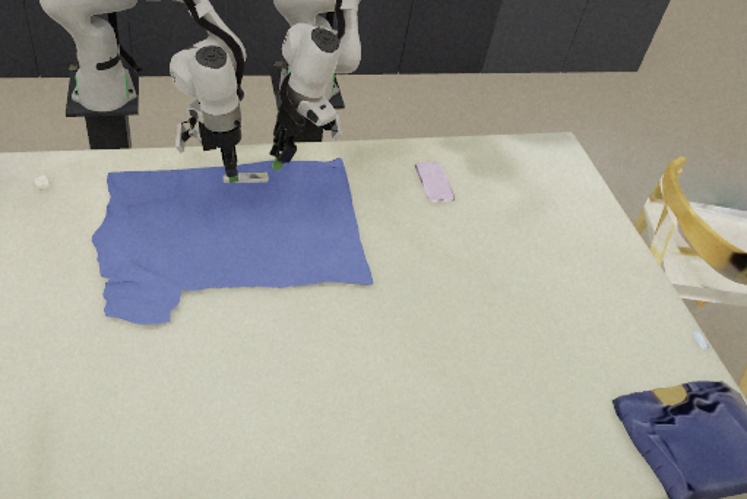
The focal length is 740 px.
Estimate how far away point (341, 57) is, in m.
1.675
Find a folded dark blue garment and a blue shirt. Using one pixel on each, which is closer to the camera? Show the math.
Folded dark blue garment: at (711, 451), depth ≈ 146.5 cm
Blue shirt: at (162, 255), depth ≈ 177.7 cm
Compare the depths: 146.5 < 177.7
Answer: folded dark blue garment
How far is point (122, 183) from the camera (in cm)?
194.7
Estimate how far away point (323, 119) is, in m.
1.640
